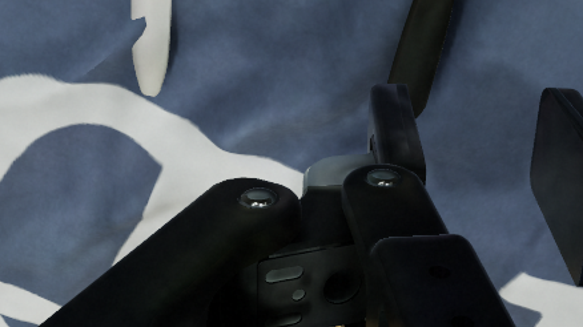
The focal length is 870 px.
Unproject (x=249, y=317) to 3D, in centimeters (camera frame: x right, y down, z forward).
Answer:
(-0.6, 2.2, 12.4)

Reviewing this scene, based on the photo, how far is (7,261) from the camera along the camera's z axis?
28.1 cm

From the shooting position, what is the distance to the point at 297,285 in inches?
4.83

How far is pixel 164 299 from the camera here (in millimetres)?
100

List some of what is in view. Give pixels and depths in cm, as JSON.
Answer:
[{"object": "dark plastic utensil", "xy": [419, 25], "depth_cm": 21.2}]

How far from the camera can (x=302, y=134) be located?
24.0 cm

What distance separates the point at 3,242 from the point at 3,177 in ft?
0.076

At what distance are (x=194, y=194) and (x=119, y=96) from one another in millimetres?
36

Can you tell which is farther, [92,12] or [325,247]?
[92,12]

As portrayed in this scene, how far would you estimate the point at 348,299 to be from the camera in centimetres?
12.7

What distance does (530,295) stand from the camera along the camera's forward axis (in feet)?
0.840

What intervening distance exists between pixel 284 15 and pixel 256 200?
0.376ft

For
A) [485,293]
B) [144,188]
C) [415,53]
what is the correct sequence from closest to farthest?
[485,293], [415,53], [144,188]

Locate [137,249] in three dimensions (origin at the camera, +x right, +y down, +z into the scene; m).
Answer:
(-0.019, 0.011, 0.109)

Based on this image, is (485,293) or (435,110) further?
(435,110)

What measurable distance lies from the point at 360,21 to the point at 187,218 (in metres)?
0.113

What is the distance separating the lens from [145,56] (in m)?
0.234

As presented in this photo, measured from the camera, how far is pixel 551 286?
25.4cm
